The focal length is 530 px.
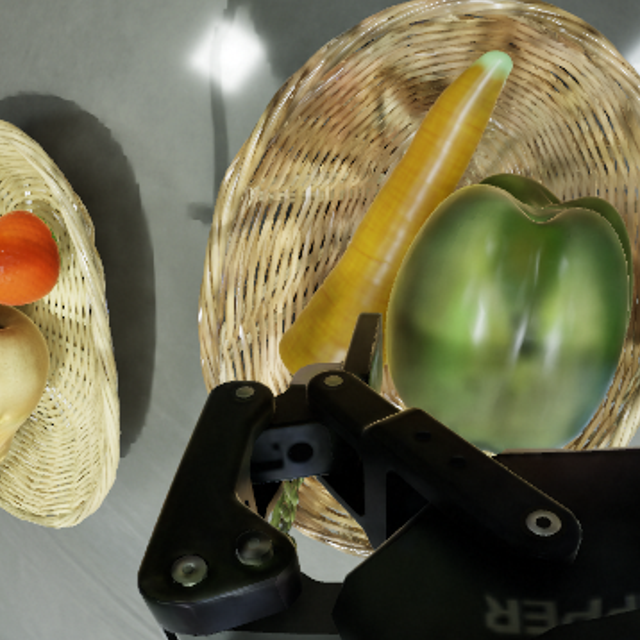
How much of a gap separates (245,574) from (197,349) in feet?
0.686

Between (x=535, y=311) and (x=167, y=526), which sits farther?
(x=535, y=311)

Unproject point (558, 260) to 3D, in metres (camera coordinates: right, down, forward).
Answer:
(0.062, -0.016, 0.129)

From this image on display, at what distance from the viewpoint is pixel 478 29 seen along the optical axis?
0.143 metres

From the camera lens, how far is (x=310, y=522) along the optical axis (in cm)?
22.9

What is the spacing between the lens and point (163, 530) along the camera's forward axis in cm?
7.6

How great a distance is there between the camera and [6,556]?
0.416 metres

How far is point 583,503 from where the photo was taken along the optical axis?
0.251 feet

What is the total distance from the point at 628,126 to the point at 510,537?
13.5 centimetres

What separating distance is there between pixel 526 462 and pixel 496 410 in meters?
0.058

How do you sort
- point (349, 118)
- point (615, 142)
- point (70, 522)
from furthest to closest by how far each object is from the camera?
point (70, 522), point (349, 118), point (615, 142)

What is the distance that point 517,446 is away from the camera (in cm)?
14.9

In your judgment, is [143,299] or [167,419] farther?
[167,419]

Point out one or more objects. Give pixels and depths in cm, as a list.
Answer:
- red toy food (8,277): 22.1 cm
- green bell pepper (471,299): 13.5 cm

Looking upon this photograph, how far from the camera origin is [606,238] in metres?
0.130

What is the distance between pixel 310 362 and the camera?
19.3cm

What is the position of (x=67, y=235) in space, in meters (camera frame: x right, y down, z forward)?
(-0.130, -0.041, 0.251)

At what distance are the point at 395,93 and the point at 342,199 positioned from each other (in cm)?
4.9
